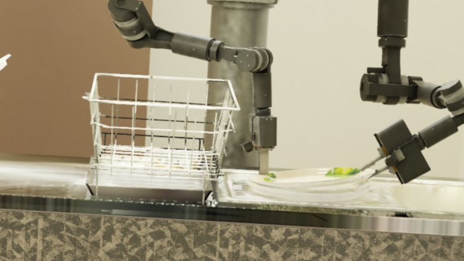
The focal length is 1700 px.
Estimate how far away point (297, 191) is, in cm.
410.0
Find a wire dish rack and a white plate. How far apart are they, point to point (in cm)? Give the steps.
Wire dish rack: at (226, 115), depth ≈ 422.6 cm
White plate: at (296, 181), depth ≈ 423.9 cm
Gap across the image ≈ 24.0 cm
Depth gap = 423.9 - 422.6 = 1.3 cm
Total distance = √(gap across the image² + depth gap²) = √(24.0² + 1.3²) = 24.0 cm
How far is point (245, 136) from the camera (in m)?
4.641
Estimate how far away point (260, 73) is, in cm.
426.7
